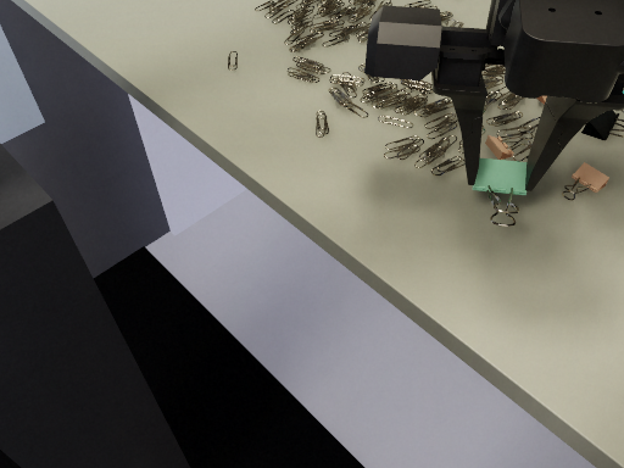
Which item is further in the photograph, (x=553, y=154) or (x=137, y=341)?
(x=137, y=341)

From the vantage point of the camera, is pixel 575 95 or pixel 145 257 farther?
pixel 145 257

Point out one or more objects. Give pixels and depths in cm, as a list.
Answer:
- peach binder clip (495, 144): 43.6 cm
- mint green binder clip (499, 176): 38.4 cm

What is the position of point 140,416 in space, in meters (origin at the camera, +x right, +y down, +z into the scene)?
(-0.195, 0.208, 0.670)

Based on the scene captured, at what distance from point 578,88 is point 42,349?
17.59 inches

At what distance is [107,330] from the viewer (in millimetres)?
546

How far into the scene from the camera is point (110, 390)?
1.971 feet

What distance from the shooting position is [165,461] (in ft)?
2.548

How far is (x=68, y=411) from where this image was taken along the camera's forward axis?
57.1cm

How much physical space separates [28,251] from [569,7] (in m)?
0.379

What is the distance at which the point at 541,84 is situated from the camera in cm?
27.3

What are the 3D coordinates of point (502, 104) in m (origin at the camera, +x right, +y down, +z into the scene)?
(0.149, -0.101, 0.468)

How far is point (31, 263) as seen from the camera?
0.440 m

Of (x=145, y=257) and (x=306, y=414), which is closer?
(x=306, y=414)

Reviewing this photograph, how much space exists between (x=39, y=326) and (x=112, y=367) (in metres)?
0.118

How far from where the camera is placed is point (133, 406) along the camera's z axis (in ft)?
2.126

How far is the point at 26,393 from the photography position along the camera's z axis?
51.4 centimetres

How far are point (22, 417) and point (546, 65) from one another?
1.671 feet
